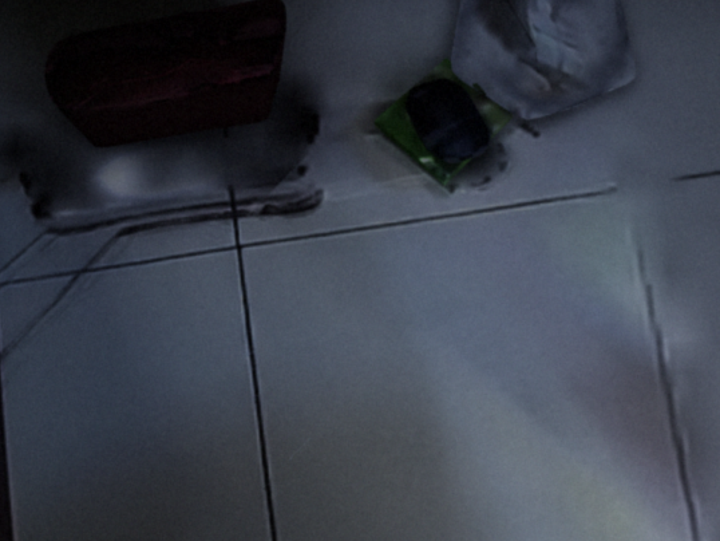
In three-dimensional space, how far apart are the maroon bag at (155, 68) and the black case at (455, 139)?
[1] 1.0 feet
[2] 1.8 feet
[1]

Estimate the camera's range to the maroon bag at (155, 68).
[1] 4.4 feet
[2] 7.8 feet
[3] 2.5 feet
[2]

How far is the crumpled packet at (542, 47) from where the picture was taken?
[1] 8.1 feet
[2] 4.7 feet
[1]

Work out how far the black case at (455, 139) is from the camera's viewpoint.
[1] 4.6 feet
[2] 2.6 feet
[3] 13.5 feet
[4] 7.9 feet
[4]

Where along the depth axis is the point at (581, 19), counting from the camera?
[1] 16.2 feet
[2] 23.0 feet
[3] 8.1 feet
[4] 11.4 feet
[3]

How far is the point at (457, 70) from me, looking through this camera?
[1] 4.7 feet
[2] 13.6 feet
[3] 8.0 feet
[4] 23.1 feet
[3]

